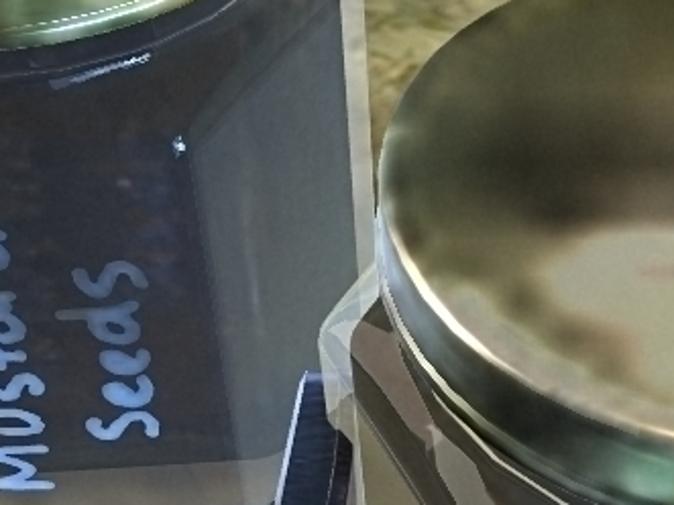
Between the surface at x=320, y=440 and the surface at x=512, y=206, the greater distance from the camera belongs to the surface at x=320, y=440.
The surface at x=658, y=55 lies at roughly 5.2 inches from the camera.
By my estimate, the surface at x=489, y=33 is 5.3 inches from the camera.
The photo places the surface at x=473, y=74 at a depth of 5.2 inches.
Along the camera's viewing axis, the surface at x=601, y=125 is 4.9 inches out.
